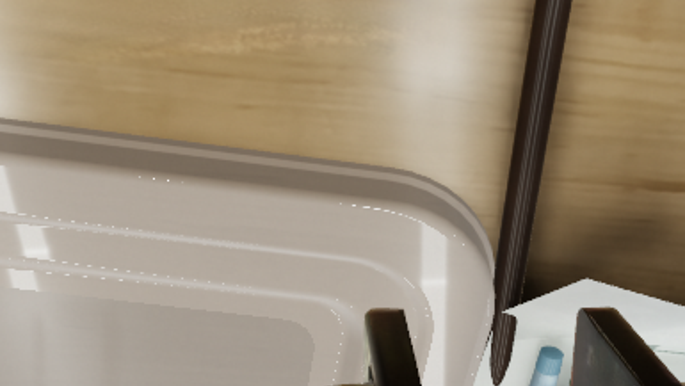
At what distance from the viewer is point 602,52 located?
259 mm

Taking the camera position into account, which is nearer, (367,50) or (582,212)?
(367,50)

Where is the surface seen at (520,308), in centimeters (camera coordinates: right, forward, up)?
(5.8, 27.8, -3.8)

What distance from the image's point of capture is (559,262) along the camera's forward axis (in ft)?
0.957

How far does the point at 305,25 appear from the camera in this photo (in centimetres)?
25.1

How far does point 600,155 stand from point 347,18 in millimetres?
92

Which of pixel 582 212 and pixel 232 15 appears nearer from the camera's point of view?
pixel 232 15

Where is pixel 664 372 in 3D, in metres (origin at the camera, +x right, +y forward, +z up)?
(0.051, 0.135, -0.028)

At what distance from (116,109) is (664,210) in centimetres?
18.0

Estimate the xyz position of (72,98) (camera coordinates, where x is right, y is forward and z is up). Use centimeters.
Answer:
(-8.3, 25.8, 2.9)

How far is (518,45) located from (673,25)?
45 mm

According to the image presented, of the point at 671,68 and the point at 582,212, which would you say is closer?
the point at 671,68

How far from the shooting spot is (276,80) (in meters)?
0.258

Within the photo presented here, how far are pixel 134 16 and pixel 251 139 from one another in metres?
0.051

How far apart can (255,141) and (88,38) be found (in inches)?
2.32

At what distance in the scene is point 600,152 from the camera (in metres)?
0.273

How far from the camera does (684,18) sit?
0.255 m

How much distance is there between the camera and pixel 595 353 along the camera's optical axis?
15.2cm

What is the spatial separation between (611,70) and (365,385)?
16.2cm

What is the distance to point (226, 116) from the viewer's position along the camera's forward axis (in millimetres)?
263

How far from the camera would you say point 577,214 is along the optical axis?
0.283 m
